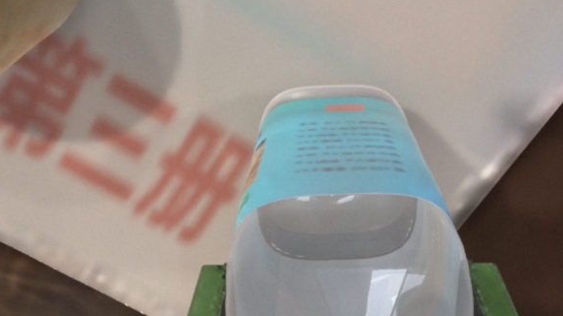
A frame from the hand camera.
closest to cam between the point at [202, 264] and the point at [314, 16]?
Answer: Closer: the point at [314, 16]
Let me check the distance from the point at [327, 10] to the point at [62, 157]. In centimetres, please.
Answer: Best guess: 12.7 cm.
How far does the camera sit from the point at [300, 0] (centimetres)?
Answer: Roughly 25.3 cm from the viewpoint.
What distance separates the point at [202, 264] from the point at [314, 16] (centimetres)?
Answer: About 12.1 cm, straight-line.
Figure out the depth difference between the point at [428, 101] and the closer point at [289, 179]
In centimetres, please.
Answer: Just about 10.2 cm.
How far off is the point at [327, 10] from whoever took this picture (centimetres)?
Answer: 25.4 cm from the camera.
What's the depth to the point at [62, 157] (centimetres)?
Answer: That's 28.3 cm.
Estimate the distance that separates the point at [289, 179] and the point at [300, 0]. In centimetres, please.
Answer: The distance is about 11.1 cm.
